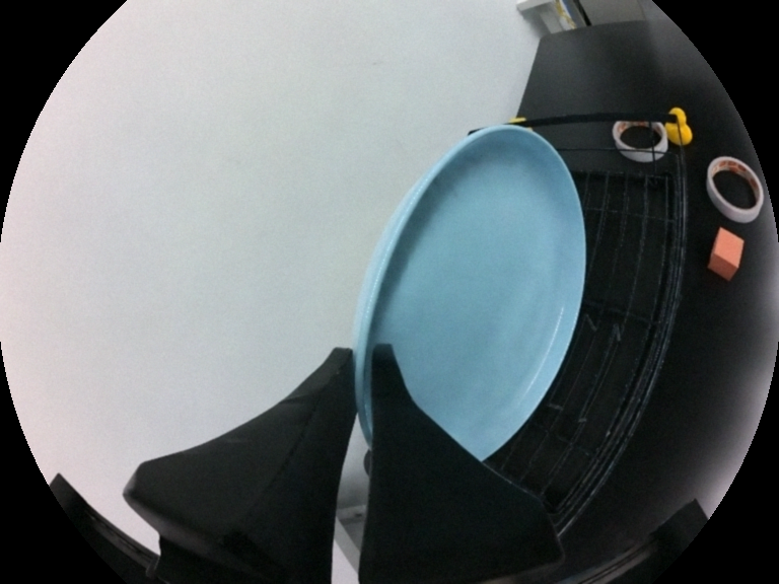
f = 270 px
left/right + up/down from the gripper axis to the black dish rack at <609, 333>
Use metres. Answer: right by 0.248 metres and down by 0.062 metres
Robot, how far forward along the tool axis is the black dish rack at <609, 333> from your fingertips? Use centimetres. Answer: 12.5 centimetres
